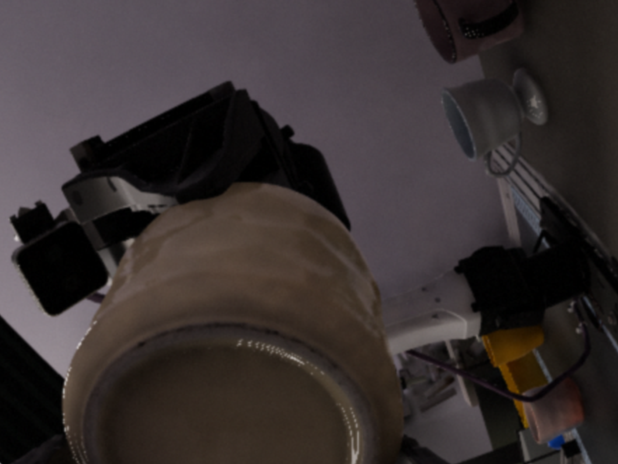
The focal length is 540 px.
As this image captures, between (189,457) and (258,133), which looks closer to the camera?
(189,457)

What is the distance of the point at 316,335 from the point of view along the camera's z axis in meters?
0.11

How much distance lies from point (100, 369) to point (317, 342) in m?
0.05

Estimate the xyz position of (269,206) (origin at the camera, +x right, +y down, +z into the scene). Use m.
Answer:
(-0.011, -0.007, 0.155)

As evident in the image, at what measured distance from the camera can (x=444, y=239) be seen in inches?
37.08

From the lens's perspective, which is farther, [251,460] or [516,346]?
[516,346]

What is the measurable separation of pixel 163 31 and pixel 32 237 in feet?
1.66

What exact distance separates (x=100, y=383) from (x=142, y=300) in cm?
2.0

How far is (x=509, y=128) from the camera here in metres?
0.54

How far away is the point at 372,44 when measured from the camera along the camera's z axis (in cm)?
73.6

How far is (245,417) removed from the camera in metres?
0.11

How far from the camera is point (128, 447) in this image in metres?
0.11

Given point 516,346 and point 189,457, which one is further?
point 516,346

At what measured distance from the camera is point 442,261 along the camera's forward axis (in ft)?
3.18

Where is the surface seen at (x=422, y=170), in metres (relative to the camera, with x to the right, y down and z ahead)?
(0.183, -0.101, 0.862)

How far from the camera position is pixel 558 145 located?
21.78 inches

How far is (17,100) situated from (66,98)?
0.252 ft

